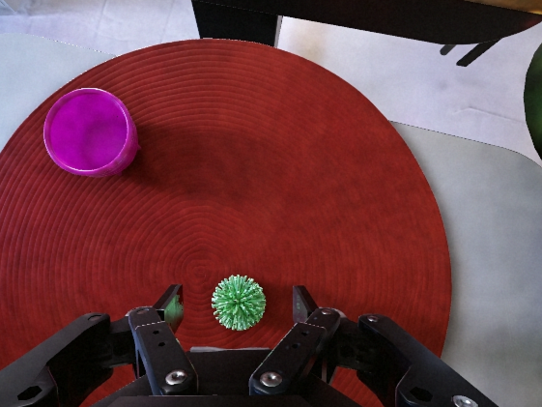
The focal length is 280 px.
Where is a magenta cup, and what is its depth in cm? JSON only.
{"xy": [74, 136], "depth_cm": 21.0}
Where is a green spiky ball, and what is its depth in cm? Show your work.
Location: (248, 301)
Edge pixels: (238, 274), (238, 330)
Size in the image = 330 − 274 = 56 px
Physical size ≈ 3.6 cm
Depth = focal length × physical size / size in the image = 280 × 3.6 / 56 = 18.0 cm
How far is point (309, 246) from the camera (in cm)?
21.6
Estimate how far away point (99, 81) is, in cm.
22.5
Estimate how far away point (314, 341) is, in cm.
9.4
